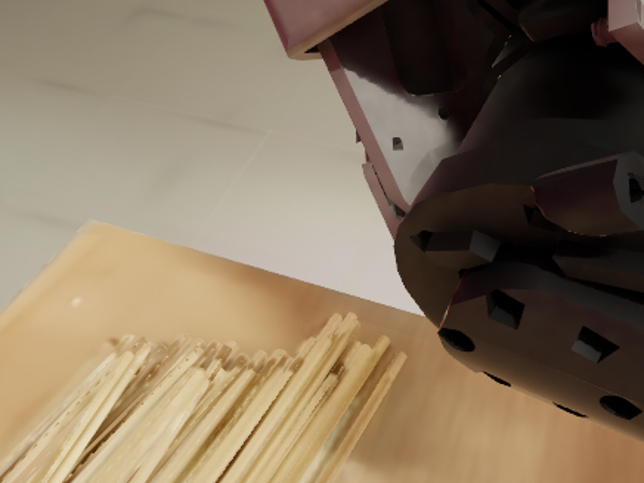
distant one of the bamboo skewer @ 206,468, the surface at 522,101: The bamboo skewer @ 206,468
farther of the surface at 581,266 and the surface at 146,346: The surface at 146,346
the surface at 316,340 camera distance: 31.2 cm
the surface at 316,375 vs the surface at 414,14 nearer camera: The surface at 414,14
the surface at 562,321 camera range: 12.4 cm
